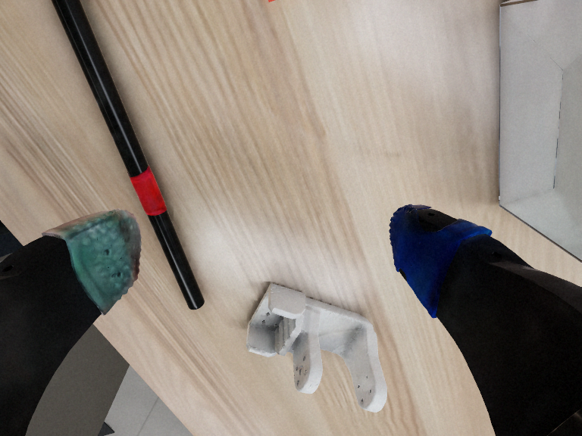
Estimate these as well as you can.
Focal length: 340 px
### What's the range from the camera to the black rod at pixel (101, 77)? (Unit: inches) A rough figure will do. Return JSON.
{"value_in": 6}

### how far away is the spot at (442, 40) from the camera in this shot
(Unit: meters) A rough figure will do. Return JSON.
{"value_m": 0.17}

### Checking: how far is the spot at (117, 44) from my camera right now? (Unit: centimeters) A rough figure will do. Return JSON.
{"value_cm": 17}

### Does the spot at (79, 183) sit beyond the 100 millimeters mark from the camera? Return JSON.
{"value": true}

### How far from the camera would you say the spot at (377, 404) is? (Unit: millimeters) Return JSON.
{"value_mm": 206}

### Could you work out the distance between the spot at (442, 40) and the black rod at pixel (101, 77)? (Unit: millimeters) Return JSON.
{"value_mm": 169}

